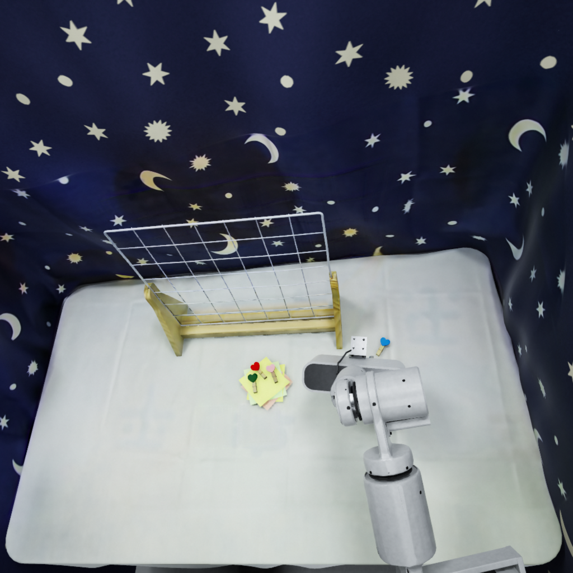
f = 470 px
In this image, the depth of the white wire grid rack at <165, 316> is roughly 95.8 cm.
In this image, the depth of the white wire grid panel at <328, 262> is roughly 80.2 cm.
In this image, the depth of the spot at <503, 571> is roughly 56.6 cm.
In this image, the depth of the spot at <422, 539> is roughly 53.8 cm.
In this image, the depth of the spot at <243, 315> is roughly 102.9 cm.
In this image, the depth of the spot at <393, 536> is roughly 53.8 cm.
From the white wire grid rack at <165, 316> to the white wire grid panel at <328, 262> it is 37.1 cm.
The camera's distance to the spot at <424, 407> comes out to 54.0 cm.
